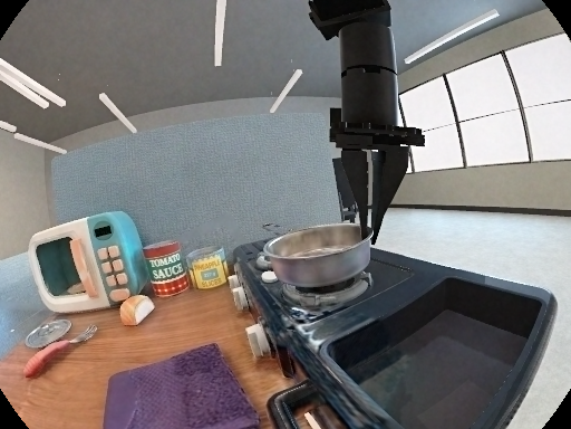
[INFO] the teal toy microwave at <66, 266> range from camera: 25.7cm
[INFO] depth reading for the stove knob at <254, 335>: 16.5cm
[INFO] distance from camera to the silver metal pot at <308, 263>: 16.1cm
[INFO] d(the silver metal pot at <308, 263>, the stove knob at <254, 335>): 7.4cm
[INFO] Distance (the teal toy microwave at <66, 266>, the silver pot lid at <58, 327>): 10.9cm
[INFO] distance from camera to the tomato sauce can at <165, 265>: 32.1cm
